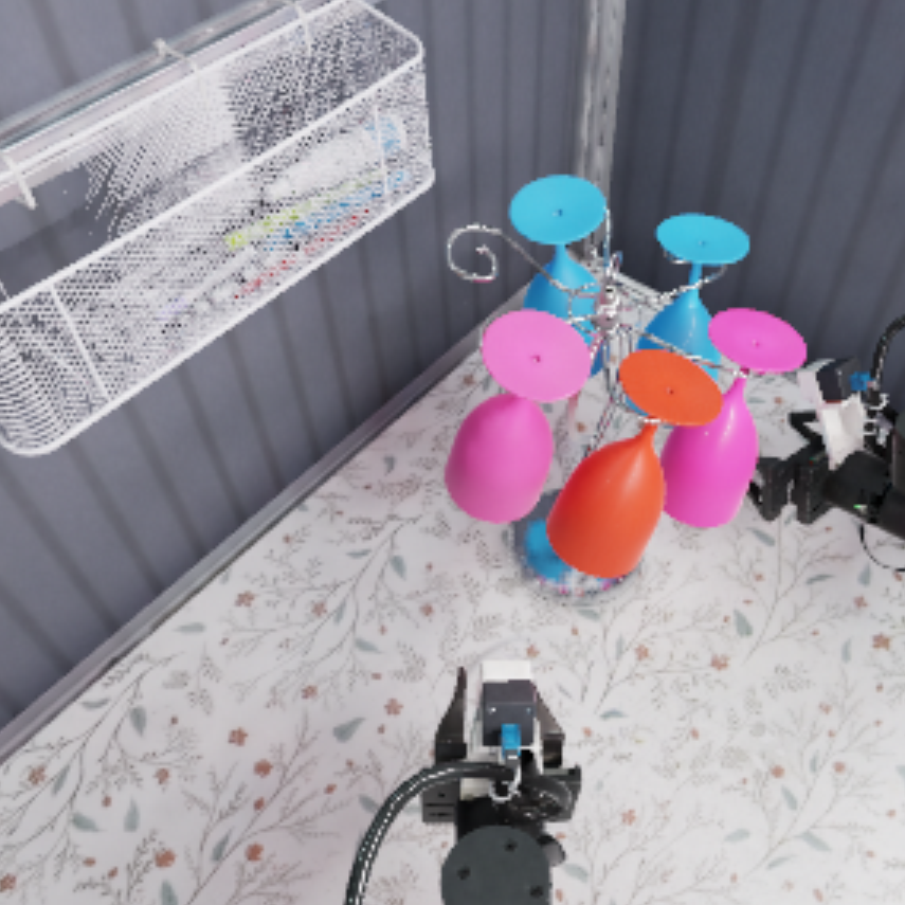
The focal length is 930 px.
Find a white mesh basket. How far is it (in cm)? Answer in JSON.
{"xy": [220, 322], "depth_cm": 64.1}
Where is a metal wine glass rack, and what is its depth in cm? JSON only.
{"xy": [608, 306], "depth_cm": 68.5}
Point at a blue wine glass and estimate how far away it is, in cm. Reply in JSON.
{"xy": [576, 217], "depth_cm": 72.7}
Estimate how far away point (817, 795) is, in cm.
82.6
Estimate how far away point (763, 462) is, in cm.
83.9
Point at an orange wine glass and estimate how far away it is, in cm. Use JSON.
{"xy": [601, 506], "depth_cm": 68.4}
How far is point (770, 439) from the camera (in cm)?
105.4
